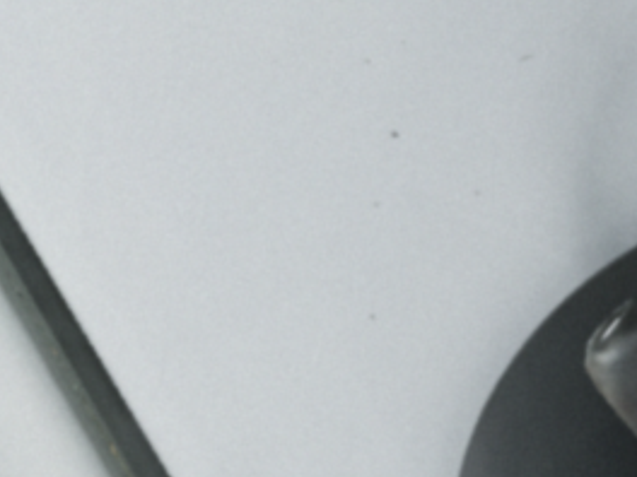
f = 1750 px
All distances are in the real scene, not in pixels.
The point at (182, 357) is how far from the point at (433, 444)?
71 mm

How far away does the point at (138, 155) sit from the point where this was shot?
432 mm

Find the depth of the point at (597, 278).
433 mm

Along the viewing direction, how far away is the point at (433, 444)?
466 mm

